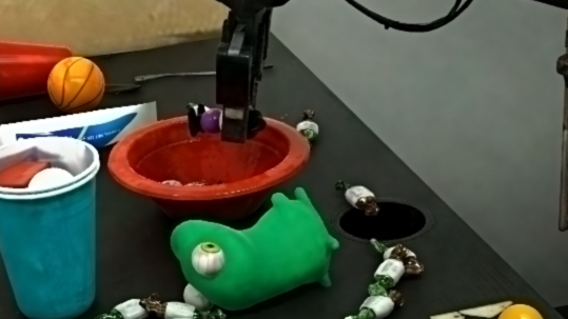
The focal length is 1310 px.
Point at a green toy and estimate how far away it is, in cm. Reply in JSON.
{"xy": [243, 283], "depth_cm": 97.1}
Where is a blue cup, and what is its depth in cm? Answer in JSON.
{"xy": [61, 285], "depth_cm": 99.0}
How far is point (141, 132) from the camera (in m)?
1.202
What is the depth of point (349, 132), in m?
1.289
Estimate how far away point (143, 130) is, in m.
1.207
